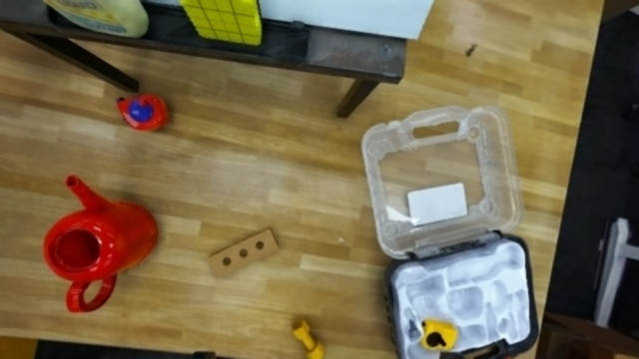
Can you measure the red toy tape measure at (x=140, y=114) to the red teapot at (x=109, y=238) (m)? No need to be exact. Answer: approximately 0.18 m
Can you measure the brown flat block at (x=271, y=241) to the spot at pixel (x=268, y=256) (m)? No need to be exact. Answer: approximately 0.03 m
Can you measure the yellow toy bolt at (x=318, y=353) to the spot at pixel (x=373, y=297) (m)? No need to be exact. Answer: approximately 0.14 m
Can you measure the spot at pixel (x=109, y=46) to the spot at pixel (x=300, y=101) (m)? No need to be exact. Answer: approximately 0.32 m
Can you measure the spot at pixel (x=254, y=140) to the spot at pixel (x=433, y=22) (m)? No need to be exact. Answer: approximately 0.42 m
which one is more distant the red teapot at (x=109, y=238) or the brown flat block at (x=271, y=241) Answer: the brown flat block
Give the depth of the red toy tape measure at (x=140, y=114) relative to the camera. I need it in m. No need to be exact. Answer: approximately 0.34 m
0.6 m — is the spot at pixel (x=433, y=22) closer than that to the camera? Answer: yes
